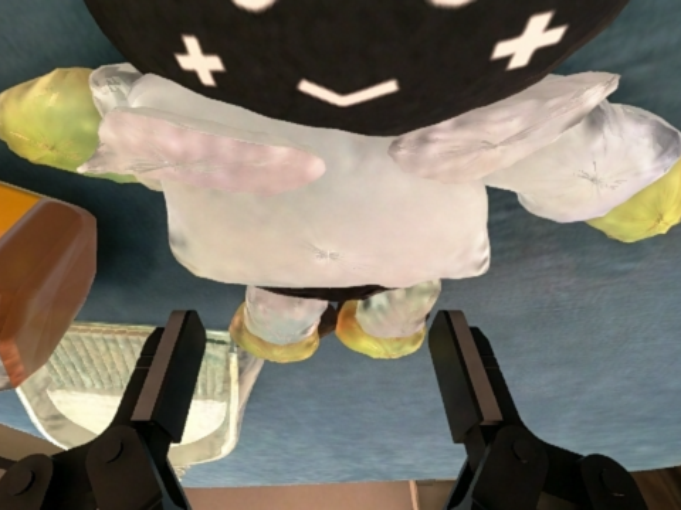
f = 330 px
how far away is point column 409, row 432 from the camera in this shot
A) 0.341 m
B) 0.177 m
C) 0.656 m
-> A
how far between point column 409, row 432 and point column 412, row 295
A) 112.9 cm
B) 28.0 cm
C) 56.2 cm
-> B
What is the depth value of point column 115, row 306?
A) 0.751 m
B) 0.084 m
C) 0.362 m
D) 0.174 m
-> D
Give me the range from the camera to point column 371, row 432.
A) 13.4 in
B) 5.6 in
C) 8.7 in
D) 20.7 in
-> A
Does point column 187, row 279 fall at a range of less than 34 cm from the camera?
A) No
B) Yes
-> B
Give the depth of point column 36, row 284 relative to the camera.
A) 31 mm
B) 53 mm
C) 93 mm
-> C
